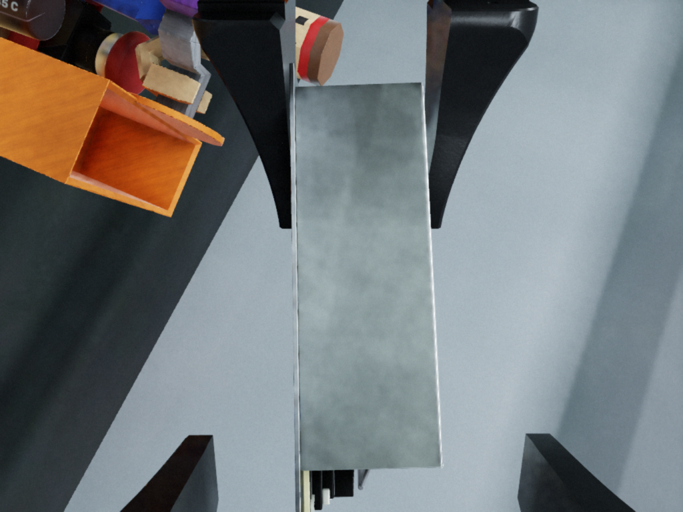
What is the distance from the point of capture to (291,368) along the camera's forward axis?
0.799 metres

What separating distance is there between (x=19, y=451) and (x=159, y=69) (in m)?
0.445

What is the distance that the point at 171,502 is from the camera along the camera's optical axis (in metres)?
0.126

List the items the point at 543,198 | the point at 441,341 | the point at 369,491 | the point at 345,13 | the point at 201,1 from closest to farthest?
the point at 201,1 < the point at 369,491 < the point at 441,341 < the point at 543,198 < the point at 345,13

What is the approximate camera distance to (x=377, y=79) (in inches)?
37.08

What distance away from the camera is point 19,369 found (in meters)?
0.540

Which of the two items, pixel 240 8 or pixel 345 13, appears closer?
pixel 240 8

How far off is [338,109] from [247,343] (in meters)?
0.660

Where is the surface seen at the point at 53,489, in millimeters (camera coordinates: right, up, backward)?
(-318, -257, -694)

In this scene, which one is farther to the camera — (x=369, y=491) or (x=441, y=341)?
(x=441, y=341)

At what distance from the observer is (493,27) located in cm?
16.2

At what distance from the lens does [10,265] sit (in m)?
0.474

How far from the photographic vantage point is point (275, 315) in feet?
2.699

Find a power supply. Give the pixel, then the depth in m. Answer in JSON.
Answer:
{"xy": [343, 253], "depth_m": 0.174}

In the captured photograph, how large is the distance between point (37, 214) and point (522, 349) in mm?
585

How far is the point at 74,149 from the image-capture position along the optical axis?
0.273 metres

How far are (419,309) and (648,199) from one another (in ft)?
2.672

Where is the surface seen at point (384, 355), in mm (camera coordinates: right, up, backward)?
(12, -27, -169)
